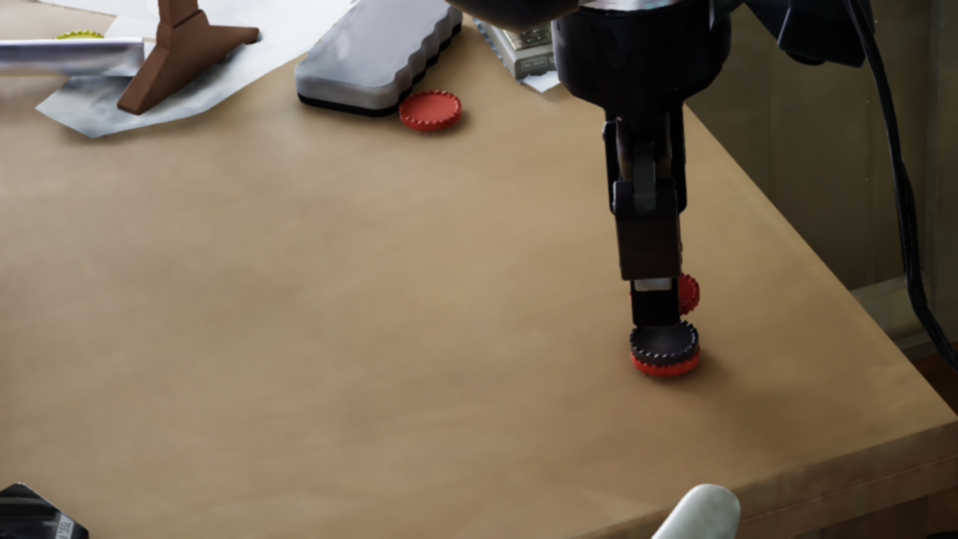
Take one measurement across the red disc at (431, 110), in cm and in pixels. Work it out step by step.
Real span ≈ 3.2 cm
Opposite edges: (399, 110), (461, 110)
Span in pixels = 461 - 399 = 62 px
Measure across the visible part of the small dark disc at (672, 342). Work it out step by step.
Real span ≈ 3.2 cm
Opposite edges: (630, 349), (698, 338)
Span in pixels = √((698 - 630)² + (349 - 338)²) = 69 px
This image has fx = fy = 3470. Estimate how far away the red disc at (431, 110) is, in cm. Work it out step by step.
Distance from the camera = focal length · real span / span in pixels = 3470 · 3.2 / 62 = 179.1 cm
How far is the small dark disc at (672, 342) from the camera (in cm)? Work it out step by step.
Distance from the camera = focal length · real span / span in pixels = 3470 · 3.2 / 69 = 160.9 cm
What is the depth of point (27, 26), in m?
1.915
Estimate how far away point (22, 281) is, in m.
1.713
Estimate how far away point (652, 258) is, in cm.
152.9
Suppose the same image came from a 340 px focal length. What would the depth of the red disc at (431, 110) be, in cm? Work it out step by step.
Distance from the camera = focal length · real span / span in pixels = 340 · 3.2 / 62 = 17.5 cm
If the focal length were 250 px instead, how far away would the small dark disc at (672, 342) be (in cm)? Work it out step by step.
Distance from the camera = focal length · real span / span in pixels = 250 · 3.2 / 69 = 11.6 cm
